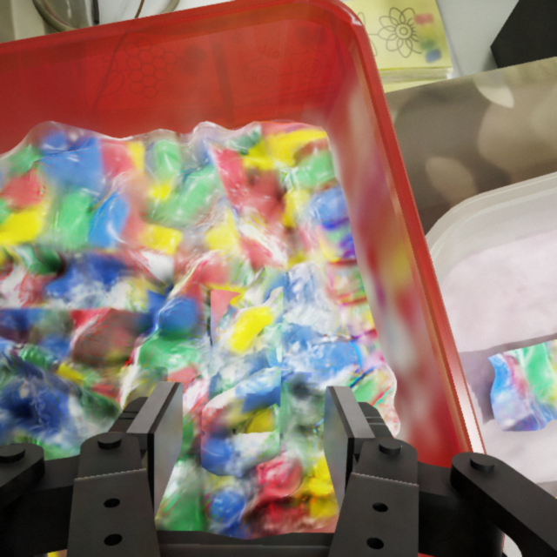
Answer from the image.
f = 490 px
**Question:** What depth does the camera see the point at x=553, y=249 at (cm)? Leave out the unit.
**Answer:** 20.4

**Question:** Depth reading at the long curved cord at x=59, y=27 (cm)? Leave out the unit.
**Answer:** 45.6

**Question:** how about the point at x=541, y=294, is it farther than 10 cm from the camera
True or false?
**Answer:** True

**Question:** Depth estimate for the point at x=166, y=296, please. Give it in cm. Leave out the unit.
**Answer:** 20.2

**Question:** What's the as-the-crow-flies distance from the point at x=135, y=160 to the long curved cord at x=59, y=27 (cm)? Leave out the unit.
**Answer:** 34.1

